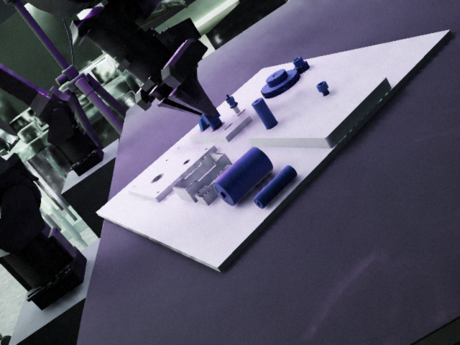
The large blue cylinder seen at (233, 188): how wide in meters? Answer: Best guess: 0.032 metres.
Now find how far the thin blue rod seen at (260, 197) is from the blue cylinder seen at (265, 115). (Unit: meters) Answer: Around 0.150 metres.
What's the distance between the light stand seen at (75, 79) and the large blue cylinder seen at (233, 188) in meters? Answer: About 0.941 metres apart.
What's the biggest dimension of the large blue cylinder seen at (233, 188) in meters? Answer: close to 0.064 metres
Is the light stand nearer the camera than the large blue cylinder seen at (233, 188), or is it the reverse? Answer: The large blue cylinder is in front.
